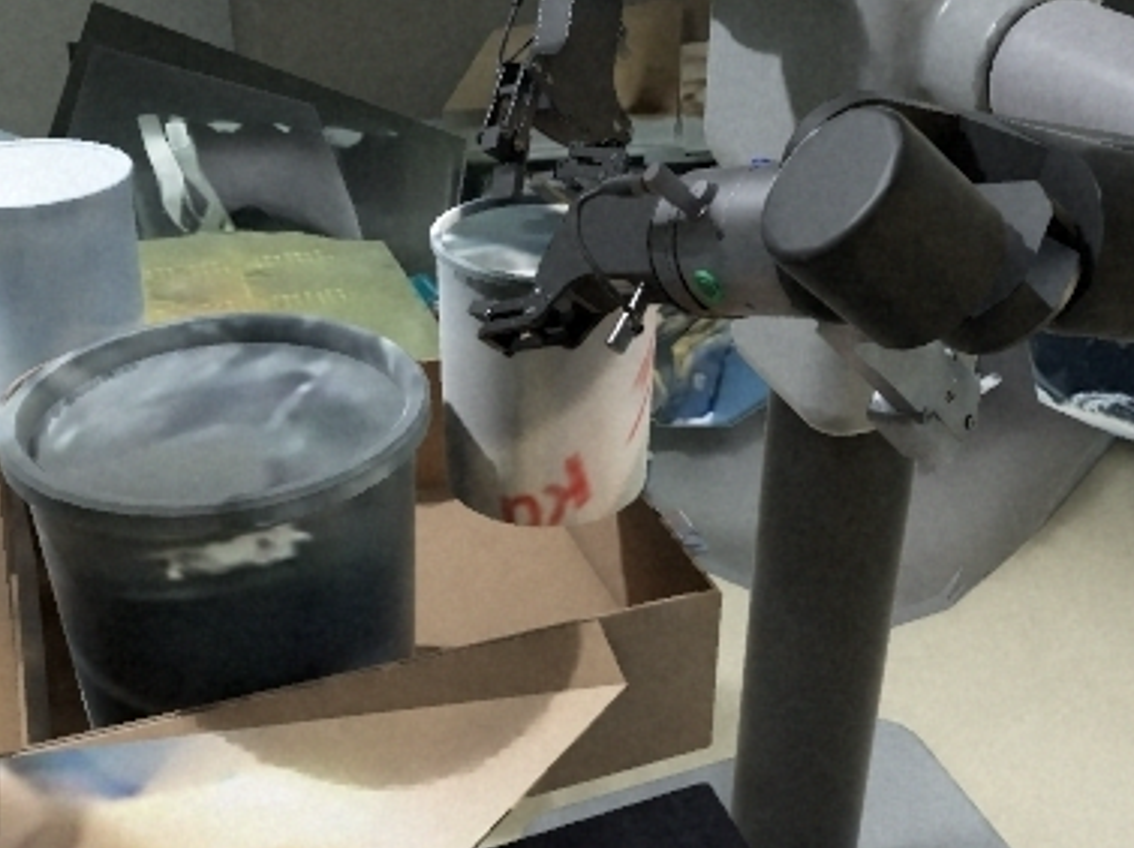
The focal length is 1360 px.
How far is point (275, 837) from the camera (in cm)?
57.2
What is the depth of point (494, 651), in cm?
66.0
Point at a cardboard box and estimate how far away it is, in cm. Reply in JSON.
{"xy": [359, 834], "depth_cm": 57.9}
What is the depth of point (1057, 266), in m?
0.443
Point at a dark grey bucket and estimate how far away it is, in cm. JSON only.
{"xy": [281, 476], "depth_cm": 61.7}
